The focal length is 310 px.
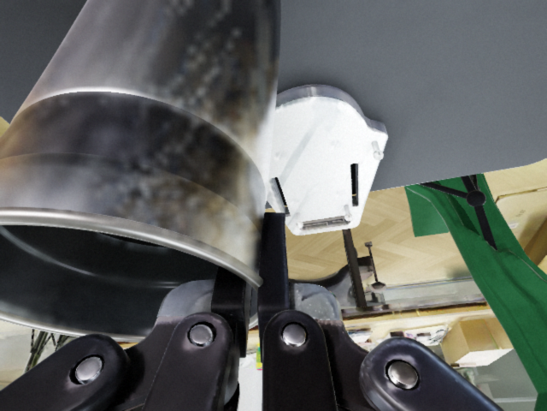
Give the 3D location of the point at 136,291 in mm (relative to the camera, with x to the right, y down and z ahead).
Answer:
(-54, 34, 121)

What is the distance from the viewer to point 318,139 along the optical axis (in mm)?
371

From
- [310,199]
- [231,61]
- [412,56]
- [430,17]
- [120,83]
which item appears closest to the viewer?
[120,83]

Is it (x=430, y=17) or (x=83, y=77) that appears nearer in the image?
(x=83, y=77)

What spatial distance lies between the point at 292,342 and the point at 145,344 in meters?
0.03

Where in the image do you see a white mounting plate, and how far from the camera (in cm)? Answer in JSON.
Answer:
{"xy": [335, 141], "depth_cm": 37.5}

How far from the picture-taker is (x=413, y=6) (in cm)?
27.7

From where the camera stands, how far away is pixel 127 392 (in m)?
0.05

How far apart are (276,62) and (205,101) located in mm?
69

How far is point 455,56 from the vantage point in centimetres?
31.5

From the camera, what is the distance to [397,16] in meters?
0.28

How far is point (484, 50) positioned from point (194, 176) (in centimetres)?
36.7

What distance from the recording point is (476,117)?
379 mm

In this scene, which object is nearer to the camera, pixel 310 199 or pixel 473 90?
pixel 473 90

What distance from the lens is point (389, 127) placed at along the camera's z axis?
15.27 inches

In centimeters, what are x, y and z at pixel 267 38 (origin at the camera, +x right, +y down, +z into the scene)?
(-0.2, -6.8, 12.7)

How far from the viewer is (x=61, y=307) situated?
0.10m
